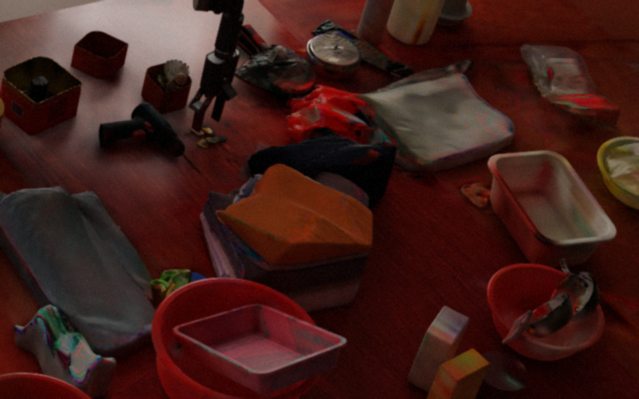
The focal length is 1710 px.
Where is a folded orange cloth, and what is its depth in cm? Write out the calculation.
Location: (284, 209)
Edge pixels: (244, 197), (357, 251)
Size in the image = sqrt((357 - 244)^2 + (251 - 197)^2) = 125 px
True size: about 25.7 cm
Distance = focal length * true size / size in the image = 1710 * 25.7 / 125 = 351.6 cm
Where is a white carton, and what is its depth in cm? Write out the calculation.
Location: (455, 325)
Edge pixels: (418, 387), (456, 311)
Size in the image = sqrt((456 - 418)^2 + (387 - 311)^2) = 85 px
True size: about 17.2 cm
Distance = focal length * true size / size in the image = 1710 * 17.2 / 85 = 346.0 cm
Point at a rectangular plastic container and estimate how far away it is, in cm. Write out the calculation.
Location: (563, 208)
Edge pixels: (507, 153), (585, 261)
Size in the image = sqrt((585 - 507)^2 + (261 - 153)^2) = 133 px
True size: about 31.0 cm
Distance = focal length * true size / size in the image = 1710 * 31.0 / 133 = 398.6 cm
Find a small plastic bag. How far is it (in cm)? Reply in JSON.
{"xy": [562, 66], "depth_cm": 438.5}
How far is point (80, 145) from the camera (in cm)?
377.0
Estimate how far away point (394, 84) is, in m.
4.180
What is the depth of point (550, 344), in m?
3.648
